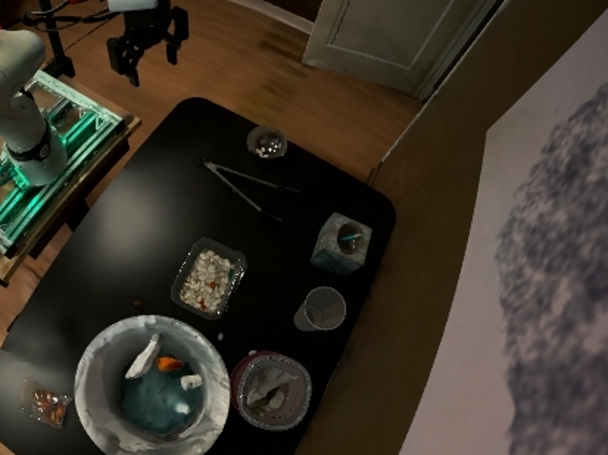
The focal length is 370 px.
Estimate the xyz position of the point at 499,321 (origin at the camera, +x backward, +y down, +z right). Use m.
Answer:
(-0.376, 0.104, 0.224)

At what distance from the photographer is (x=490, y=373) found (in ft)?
1.12

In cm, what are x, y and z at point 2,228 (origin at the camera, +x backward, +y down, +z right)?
(-75.4, -0.5, -78.8)

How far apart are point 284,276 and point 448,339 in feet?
1.95

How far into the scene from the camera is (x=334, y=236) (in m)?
0.94

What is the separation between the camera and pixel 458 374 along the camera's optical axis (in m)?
0.39

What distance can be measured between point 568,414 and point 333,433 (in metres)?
0.58

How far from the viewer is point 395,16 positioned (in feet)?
6.33

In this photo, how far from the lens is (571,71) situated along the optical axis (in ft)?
1.43

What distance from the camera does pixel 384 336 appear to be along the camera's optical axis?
2.519ft

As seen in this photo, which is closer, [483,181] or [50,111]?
[483,181]

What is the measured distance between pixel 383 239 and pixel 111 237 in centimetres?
79.2

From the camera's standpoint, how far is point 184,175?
103.6cm

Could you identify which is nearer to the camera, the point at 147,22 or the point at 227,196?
the point at 147,22

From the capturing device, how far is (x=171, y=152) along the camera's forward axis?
1.05 meters

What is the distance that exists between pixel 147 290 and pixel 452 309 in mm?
725

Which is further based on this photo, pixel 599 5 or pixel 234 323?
pixel 234 323
